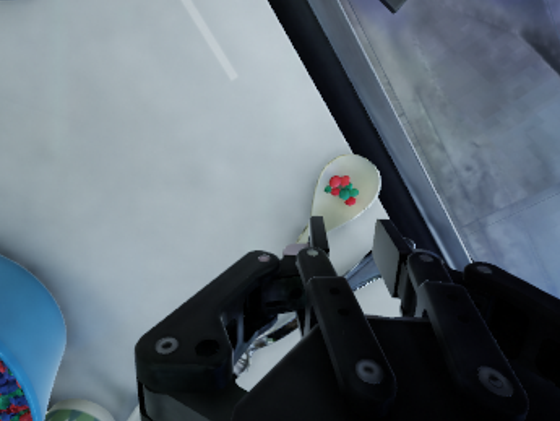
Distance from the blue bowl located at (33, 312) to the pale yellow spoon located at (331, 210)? ~7.9in
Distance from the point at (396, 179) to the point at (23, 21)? ~10.2in
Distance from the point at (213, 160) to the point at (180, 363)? ~5.4in
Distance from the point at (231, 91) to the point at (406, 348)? ~6.0in
